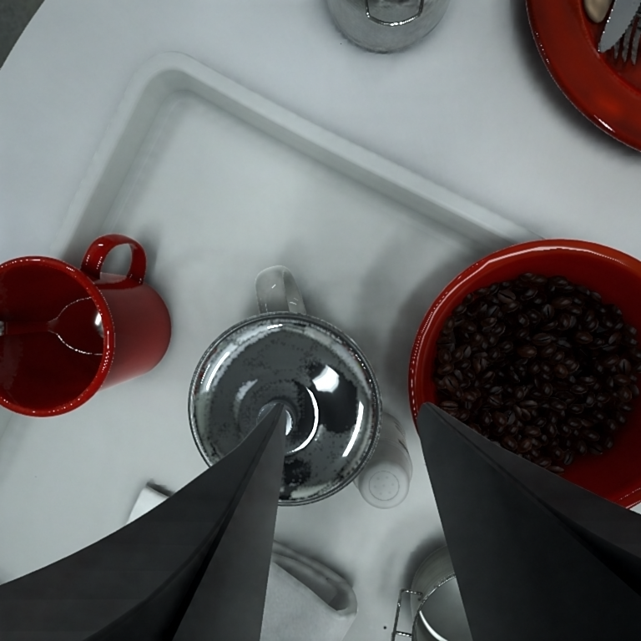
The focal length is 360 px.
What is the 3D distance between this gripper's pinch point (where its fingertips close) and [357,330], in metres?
0.146

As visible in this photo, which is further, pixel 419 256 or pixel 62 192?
pixel 62 192

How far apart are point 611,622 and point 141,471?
0.311 metres

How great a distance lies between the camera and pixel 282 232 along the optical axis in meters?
0.270

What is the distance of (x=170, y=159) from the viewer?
27.4cm

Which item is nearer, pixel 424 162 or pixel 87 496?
pixel 424 162

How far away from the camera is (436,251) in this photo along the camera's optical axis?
0.858 ft

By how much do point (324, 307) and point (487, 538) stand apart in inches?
7.98

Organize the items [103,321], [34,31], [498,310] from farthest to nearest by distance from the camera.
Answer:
1. [34,31]
2. [498,310]
3. [103,321]

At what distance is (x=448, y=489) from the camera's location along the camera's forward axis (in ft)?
0.323

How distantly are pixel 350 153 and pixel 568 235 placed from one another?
16.5 centimetres

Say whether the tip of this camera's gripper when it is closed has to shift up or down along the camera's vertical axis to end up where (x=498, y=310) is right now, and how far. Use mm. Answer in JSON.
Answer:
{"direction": "up", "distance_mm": 37}

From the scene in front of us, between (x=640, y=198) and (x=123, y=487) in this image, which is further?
(x=123, y=487)

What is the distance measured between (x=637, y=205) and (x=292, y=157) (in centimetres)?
24.5

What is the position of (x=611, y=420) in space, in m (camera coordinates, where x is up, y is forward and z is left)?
(-0.063, 0.227, -0.182)

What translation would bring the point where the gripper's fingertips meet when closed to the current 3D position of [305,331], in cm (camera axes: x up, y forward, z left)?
(2.6, 4.1, 1.8)

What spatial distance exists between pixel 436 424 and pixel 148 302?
0.713 ft

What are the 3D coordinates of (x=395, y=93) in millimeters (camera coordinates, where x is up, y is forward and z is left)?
(166, 263, -54)

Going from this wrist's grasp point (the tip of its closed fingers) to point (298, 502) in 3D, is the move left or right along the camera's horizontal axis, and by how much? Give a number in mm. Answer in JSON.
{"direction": "left", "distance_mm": 22}

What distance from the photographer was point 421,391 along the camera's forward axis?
21.3 centimetres

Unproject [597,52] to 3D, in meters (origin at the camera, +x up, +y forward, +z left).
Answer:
(0.177, 0.239, -0.183)

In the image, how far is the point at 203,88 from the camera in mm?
254

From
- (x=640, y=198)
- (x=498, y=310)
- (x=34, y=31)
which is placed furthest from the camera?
(x=34, y=31)

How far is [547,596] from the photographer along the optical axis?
0.191 ft

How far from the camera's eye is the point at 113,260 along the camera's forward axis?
0.280 meters

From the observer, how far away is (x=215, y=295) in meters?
0.275

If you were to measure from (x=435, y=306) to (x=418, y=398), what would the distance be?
54mm
